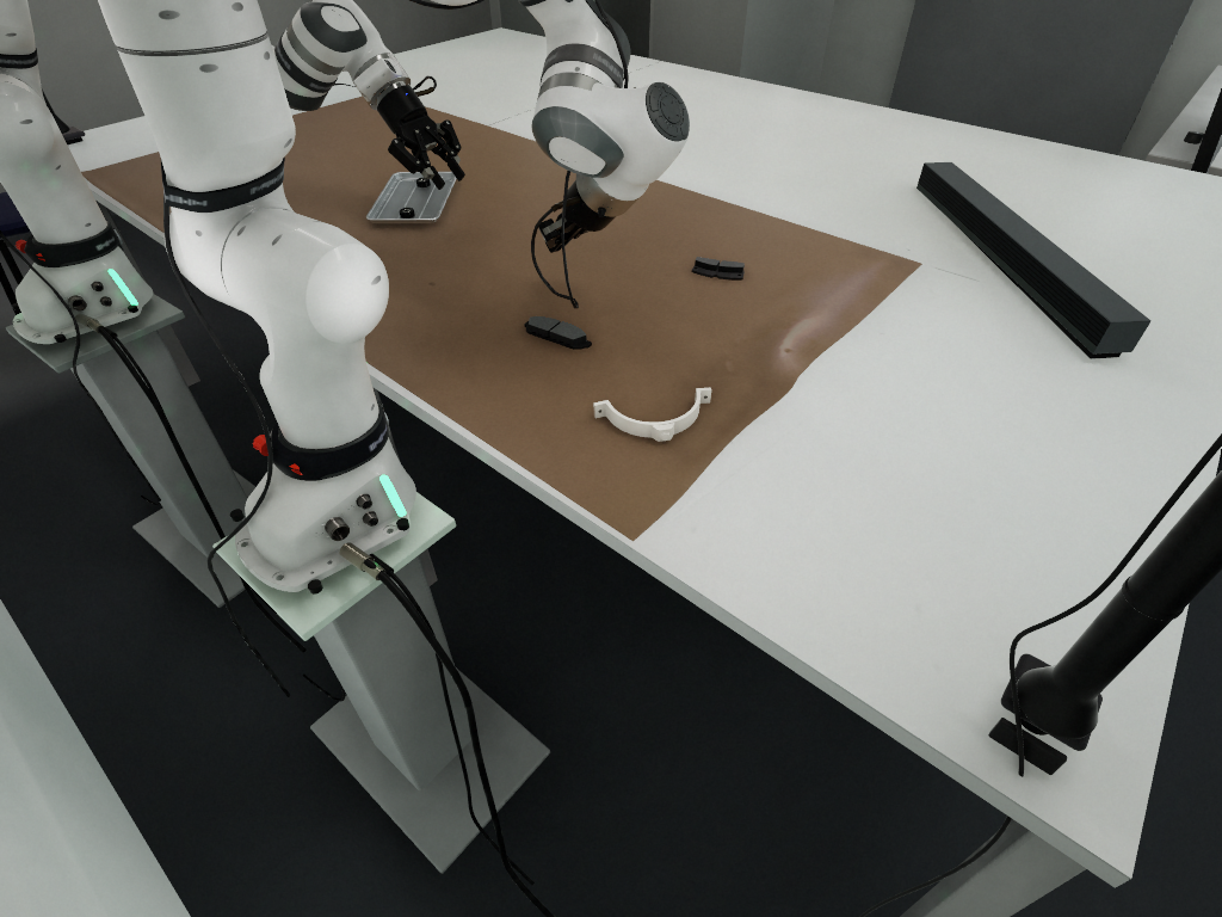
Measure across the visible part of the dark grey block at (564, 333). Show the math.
True size ≈ 10.7 cm
Edges: (527, 321), (591, 343)
Apparent size = √((591 − 527)² + (343 − 321)²) = 68 px
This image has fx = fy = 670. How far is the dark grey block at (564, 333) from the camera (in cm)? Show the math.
Distance from the camera = focal length × true size / apparent size = 670 × 10.7 / 68 = 105.4 cm
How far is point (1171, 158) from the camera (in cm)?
160.6
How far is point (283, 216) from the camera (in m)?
0.623
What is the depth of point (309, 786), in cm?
125.4
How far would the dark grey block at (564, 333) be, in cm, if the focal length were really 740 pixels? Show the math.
Distance from the camera = focal length × true size / apparent size = 740 × 10.7 / 68 = 116.4 cm
